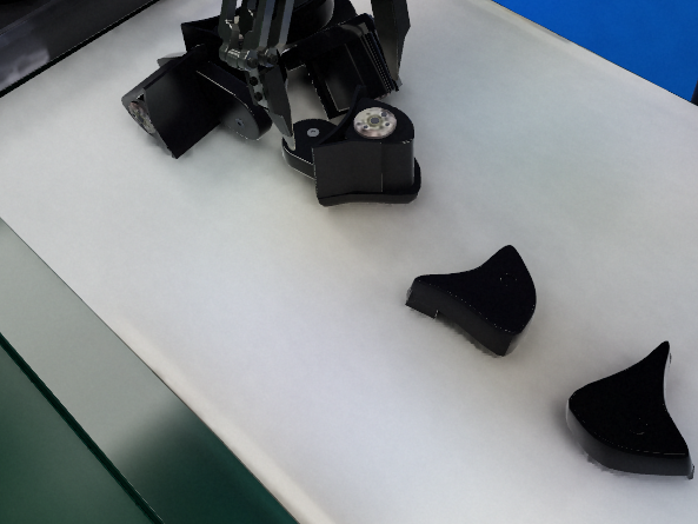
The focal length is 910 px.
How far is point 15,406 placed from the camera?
538 mm

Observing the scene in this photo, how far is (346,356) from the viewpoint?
529 millimetres

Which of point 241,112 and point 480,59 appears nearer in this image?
point 241,112

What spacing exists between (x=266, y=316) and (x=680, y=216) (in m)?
0.270

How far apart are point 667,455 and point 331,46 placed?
0.328 metres

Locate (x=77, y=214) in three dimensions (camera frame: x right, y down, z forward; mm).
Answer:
(-184, -32, 609)

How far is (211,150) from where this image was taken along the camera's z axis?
64.2cm

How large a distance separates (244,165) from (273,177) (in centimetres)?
2.5

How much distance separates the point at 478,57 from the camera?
2.268 feet

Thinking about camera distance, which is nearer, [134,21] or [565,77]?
[565,77]

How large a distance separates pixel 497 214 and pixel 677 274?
11.5 cm

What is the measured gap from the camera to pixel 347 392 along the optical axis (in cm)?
51.4

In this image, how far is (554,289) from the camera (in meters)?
0.553

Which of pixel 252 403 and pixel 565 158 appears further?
pixel 565 158

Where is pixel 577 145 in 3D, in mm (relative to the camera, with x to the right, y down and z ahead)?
(156, -80, 628)

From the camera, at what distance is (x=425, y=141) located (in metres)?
0.637

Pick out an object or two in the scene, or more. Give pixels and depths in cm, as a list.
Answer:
- black bracket [212, 97]: 62.8 cm
- black cap [635, 399]: 46.8 cm

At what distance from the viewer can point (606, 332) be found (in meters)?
0.532
